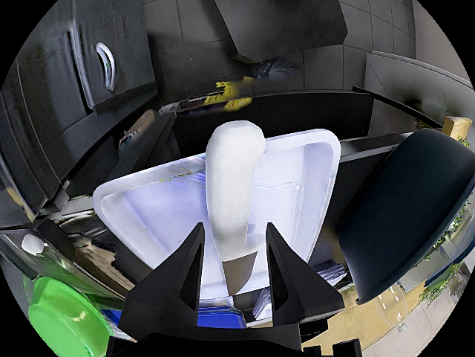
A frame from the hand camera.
How much left-right adjustment before the fingers are lined up with the big blue bowl at <367, 244>?
=> right: 18.3 cm
how much distance between gripper fingers and the dark drawer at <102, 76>
=> 42.1 cm
What distance is the big blue bowl at <367, 244> from the camera at?
=> 18.3 cm
